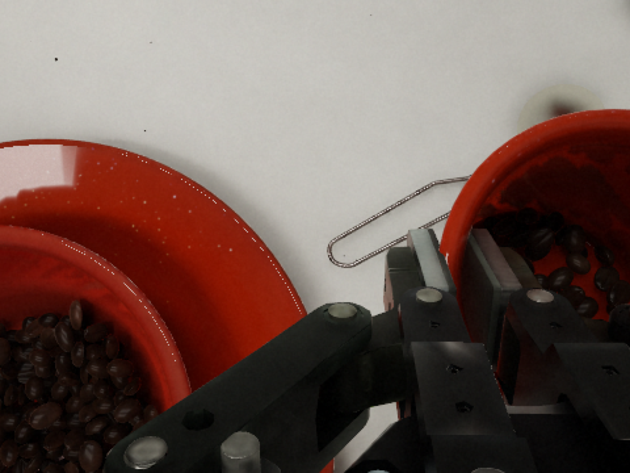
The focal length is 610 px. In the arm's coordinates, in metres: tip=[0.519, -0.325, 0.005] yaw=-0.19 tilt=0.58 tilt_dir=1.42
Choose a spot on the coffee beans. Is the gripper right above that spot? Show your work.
Coffee beans: at (9, 453)
Spot straight below the gripper: (405, 290)
Gap right in the picture: about -0.166 m
Gap up in the picture: about -0.070 m
Picture right, in the arm's axes = (cos(yaw), sin(yaw)) = (cos(-0.19), sin(-0.19)) = (0.982, -0.189)
Picture up, in the arm's axes = (-sin(yaw), cos(yaw)) = (0.189, 0.982)
Move = gap right * picture right + gap up * picture up = -0.166 * (0.982, -0.189) + (-0.070) * (0.189, 0.982) = (-0.176, -0.037) m
Target = tip + move = (0.519, -0.325) + (-0.176, -0.037) = (0.343, -0.362) m
Distance to move = sqrt((-0.176)^2 + (-0.037)^2) = 0.180 m
Lined up (within 0.02 m)? 0.180 >= 0.02, so no
